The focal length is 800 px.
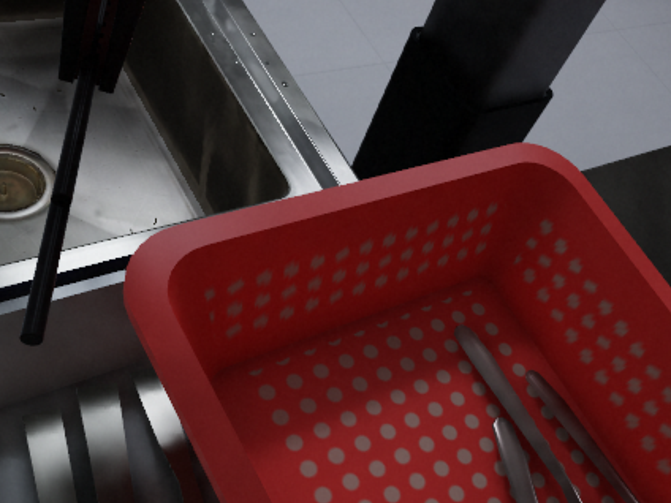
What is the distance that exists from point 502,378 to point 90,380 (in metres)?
0.181

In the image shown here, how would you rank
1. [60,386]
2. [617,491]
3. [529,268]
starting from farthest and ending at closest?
[529,268], [617,491], [60,386]

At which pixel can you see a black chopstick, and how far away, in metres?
[43, 261], 0.222 metres

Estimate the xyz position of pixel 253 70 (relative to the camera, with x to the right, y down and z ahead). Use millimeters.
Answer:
(-86, -196, 897)

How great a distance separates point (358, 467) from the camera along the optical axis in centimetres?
33.4

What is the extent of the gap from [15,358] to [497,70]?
0.764 metres

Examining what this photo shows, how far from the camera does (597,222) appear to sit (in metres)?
0.371

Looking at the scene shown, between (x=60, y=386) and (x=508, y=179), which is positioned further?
(x=508, y=179)

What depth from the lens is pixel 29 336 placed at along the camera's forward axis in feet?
0.678

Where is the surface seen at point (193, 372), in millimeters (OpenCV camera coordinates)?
(-46, 40, 268)

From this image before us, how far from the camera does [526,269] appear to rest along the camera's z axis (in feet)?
1.315

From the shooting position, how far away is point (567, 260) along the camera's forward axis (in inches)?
15.11

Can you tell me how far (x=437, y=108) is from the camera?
1.042 meters

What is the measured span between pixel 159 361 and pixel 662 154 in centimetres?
41.1

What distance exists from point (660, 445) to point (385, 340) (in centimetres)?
13.7

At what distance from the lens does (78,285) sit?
0.310 meters

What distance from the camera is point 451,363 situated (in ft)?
1.241

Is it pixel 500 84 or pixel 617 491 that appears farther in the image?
pixel 500 84
